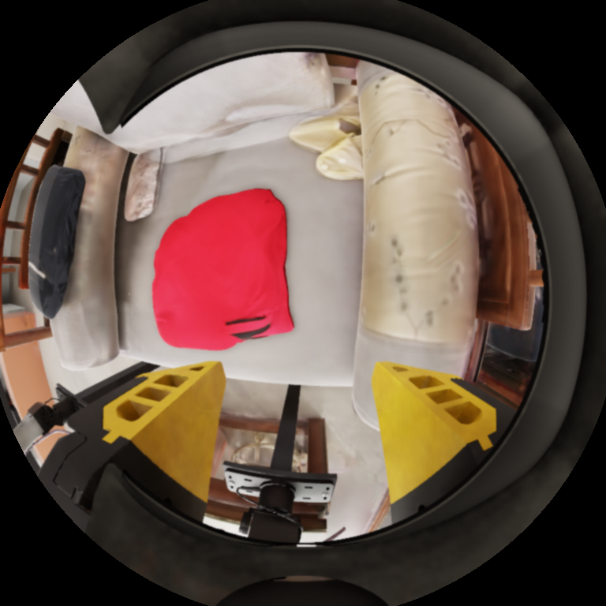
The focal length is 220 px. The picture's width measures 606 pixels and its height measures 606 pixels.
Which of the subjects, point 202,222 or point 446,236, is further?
point 202,222

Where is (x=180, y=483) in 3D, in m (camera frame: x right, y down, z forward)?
(-0.039, 0.058, 0.045)

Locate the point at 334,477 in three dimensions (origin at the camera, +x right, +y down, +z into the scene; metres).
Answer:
(0.056, 0.313, 0.301)

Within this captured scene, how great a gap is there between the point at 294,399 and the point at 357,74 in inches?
31.85

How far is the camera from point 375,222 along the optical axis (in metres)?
0.222

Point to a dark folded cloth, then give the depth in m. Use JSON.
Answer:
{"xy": [66, 242], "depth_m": 0.169}

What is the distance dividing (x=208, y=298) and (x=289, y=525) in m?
0.357

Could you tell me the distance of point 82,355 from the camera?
0.232 meters

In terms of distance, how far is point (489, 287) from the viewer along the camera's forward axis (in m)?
0.208

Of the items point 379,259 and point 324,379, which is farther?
point 324,379

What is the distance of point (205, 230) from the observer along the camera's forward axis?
29.4 cm

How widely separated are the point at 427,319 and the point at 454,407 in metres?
0.153

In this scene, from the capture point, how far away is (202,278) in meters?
0.300

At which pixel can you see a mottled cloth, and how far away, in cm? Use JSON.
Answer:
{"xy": [140, 204], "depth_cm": 30.4}

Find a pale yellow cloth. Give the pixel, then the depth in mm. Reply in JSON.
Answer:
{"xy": [338, 165], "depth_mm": 294}

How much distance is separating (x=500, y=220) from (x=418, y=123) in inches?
6.03

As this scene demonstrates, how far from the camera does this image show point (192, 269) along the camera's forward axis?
30.0 cm

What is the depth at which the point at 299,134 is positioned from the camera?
28.9 cm

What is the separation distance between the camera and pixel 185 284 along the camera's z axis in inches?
11.90

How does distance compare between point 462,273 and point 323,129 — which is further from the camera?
point 323,129

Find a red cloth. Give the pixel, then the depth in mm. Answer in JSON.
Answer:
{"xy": [230, 278], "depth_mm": 299}
